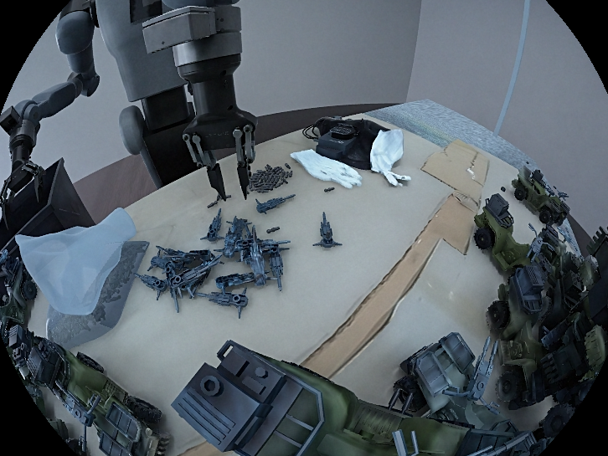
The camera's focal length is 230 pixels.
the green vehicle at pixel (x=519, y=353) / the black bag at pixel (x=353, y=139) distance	0.574 m.
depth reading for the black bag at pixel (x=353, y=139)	0.543 m.
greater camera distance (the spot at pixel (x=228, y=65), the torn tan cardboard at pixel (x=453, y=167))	The torn tan cardboard at pixel (x=453, y=167).
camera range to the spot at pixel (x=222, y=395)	0.077 m.
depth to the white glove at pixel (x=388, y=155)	0.510 m.
